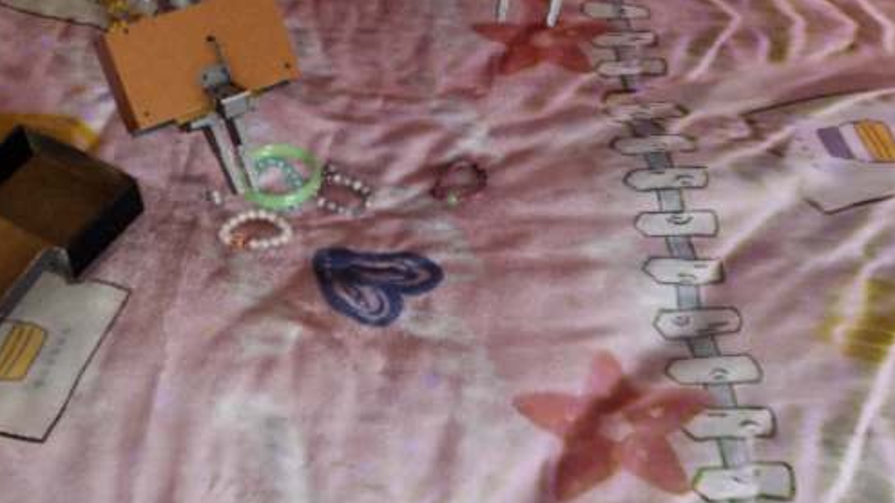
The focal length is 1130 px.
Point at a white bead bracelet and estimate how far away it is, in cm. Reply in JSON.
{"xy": [230, 237], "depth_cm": 109.6}
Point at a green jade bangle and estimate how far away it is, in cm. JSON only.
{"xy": [270, 149], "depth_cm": 104.1}
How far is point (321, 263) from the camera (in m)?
1.094
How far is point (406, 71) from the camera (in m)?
1.291
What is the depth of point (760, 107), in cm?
126.0
